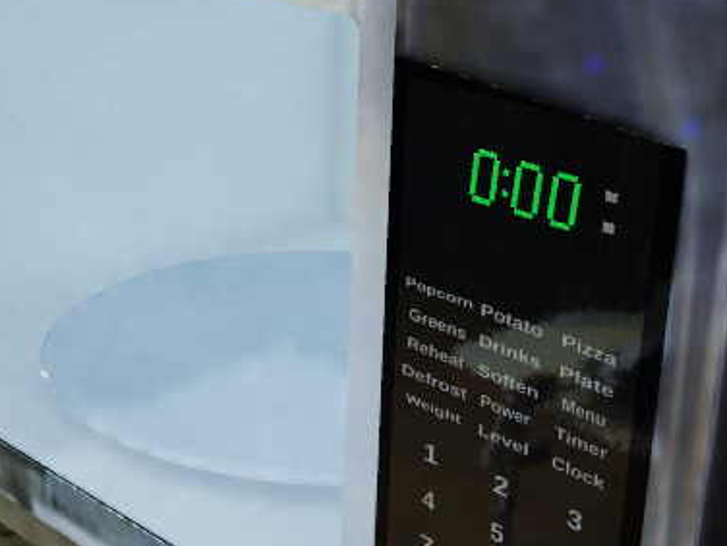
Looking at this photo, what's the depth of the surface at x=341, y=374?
25.1 in
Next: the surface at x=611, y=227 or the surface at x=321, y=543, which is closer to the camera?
the surface at x=611, y=227
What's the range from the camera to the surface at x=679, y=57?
11.2 in
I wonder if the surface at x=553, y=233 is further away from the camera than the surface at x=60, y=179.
no
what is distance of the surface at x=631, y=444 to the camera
12.4 in
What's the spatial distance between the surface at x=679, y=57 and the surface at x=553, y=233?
2.0 in
